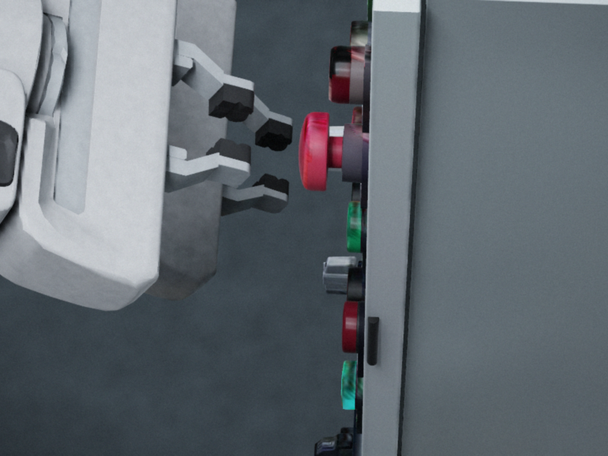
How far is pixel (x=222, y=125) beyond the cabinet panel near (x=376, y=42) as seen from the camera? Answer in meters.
0.58 meters
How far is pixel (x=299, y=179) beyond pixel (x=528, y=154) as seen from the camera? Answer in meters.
1.83 meters
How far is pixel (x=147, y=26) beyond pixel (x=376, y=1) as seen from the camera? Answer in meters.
0.29 meters
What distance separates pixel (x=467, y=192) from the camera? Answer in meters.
1.19 meters
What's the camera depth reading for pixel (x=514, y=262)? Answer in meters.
1.25 meters
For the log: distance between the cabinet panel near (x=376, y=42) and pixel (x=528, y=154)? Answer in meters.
0.11 meters
